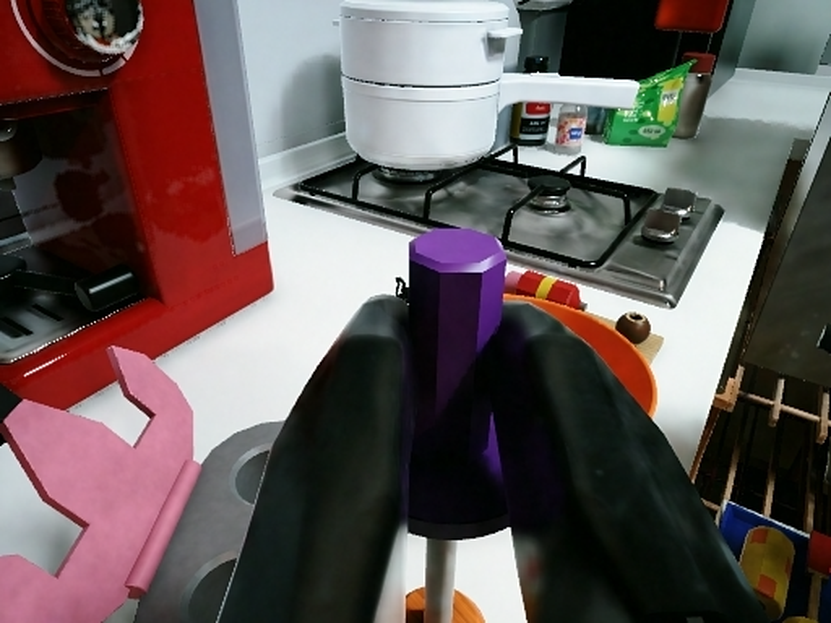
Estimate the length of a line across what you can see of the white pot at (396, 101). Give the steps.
Real span ≈ 34.6 cm
Edges: (344, 91), (634, 97)
Span in the image = √((634 − 344)² + (97 − 91)²) = 290 px
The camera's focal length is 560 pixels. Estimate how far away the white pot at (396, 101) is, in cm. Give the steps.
Depth = focal length × real span / span in the image = 560 × 34.6 / 290 = 66.8 cm
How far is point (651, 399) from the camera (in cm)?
29.4
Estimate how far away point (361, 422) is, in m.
0.062
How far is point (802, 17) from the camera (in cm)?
139.8
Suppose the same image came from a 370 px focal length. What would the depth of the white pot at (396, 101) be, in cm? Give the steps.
Depth = focal length × real span / span in the image = 370 × 34.6 / 290 = 44.1 cm
